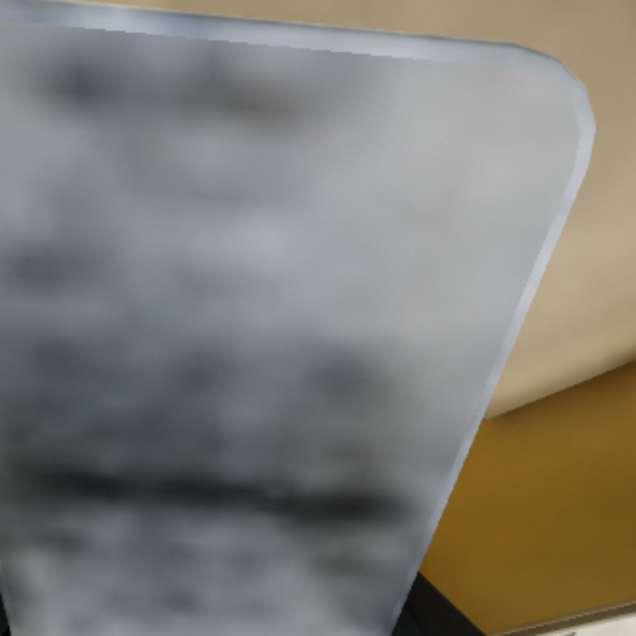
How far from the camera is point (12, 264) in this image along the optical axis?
51mm

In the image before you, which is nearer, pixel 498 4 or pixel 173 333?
pixel 173 333

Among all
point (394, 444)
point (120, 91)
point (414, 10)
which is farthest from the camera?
point (414, 10)

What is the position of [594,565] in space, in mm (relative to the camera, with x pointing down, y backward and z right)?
(66, -195, 72)

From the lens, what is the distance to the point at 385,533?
0.073 metres

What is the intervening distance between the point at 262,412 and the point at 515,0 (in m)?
0.129

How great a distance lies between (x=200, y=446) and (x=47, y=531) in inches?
0.86

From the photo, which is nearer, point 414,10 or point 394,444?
point 394,444

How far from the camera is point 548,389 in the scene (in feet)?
0.757

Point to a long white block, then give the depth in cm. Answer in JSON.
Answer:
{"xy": [350, 268], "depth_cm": 5.3}

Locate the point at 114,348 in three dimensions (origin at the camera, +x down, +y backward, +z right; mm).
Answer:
(3, -56, -17)

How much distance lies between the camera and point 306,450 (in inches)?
2.56

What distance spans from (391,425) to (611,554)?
158 mm

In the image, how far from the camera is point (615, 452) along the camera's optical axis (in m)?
0.210

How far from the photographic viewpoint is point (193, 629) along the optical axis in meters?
0.085

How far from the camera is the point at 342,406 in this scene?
0.062 m

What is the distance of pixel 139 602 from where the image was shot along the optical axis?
0.081m
